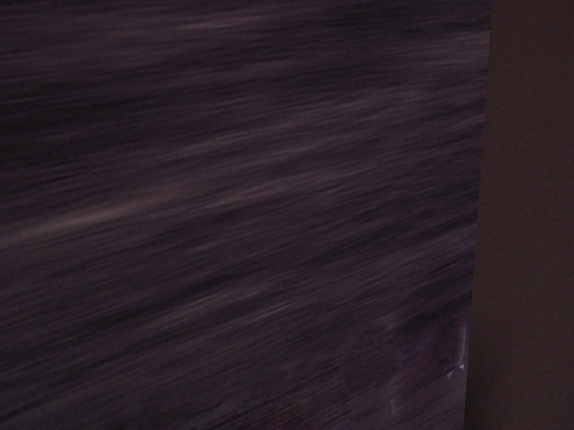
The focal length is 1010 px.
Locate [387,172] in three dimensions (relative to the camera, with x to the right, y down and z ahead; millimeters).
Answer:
(62, -26, 619)

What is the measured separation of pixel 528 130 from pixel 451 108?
10.7 cm

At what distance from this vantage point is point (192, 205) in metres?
0.510

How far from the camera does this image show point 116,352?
0.497 metres

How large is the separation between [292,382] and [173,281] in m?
0.125

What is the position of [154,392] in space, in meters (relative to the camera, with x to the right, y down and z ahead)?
(-0.066, 0.089, 0.521)

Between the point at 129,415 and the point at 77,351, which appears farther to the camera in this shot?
the point at 129,415

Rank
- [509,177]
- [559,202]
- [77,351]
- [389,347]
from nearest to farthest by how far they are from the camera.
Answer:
[77,351] → [389,347] → [509,177] → [559,202]

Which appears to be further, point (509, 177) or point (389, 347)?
point (509, 177)

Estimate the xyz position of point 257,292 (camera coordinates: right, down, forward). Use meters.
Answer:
(-0.016, 0.043, 0.560)

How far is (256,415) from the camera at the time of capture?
58.3 centimetres

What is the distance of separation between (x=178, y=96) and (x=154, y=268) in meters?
0.085

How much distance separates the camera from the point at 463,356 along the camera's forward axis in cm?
73.8

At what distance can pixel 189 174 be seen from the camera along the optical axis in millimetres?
504

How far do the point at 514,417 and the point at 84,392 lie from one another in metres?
0.444

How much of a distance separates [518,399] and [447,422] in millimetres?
105

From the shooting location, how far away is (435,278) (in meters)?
0.686

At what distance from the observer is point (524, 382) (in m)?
0.820

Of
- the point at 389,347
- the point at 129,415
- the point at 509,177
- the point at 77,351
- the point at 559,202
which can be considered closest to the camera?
the point at 77,351

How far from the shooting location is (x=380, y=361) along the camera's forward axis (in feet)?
2.169

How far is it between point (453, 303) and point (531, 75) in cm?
17.5

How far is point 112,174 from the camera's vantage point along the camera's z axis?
47.0cm
